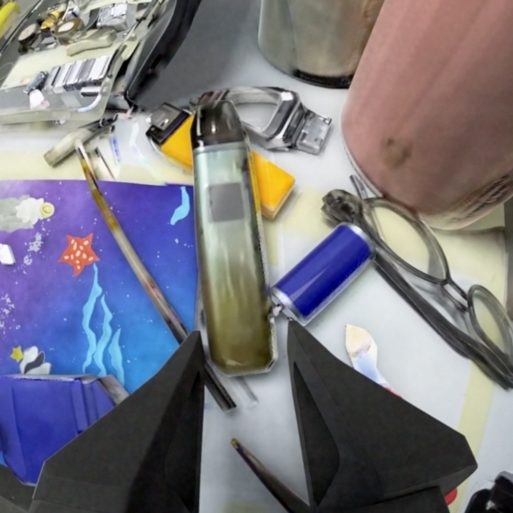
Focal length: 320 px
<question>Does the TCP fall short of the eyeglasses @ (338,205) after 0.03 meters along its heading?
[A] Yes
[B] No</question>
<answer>[A]</answer>
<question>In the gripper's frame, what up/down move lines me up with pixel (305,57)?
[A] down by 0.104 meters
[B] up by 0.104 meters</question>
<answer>[B]</answer>
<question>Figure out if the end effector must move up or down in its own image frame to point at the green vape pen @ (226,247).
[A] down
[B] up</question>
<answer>[B]</answer>
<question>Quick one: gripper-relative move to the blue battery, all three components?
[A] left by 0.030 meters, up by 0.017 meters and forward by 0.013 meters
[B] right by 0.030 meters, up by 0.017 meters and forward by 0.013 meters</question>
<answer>[B]</answer>
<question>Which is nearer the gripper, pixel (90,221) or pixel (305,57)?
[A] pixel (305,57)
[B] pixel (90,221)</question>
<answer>[B]</answer>
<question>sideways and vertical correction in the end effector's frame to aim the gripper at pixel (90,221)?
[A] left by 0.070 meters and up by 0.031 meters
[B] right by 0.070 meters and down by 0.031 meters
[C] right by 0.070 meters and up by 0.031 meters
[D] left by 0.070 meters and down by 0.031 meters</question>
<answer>[A]</answer>
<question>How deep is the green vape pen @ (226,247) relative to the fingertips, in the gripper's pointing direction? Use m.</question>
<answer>0.020 meters</answer>
